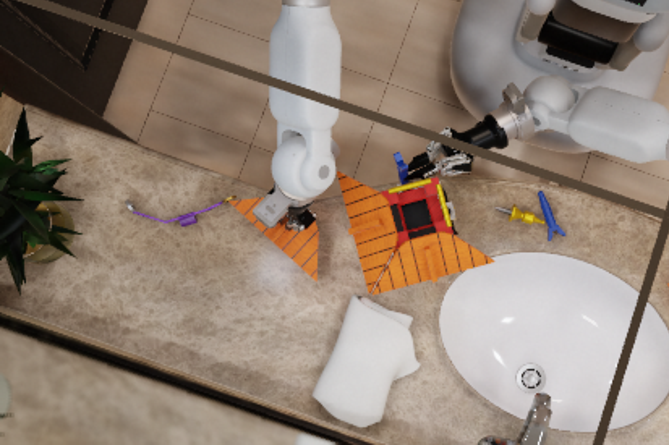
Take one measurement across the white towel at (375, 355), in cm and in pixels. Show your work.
Actual size ~ 22.2 cm
Endpoints: (348, 422), (394, 310)
Apparent size = sqrt((394 - 348)**2 + (422 - 310)**2) = 121 px
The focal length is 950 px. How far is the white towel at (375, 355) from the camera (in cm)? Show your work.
Depth = focal length * actual size / apparent size = 950 * 22.2 / 121 = 174.3 cm
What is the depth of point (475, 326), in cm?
195.5
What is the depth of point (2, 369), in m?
1.19
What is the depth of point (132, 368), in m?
1.59
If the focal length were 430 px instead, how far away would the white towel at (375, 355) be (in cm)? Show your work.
Depth = focal length * actual size / apparent size = 430 * 22.2 / 121 = 78.9 cm
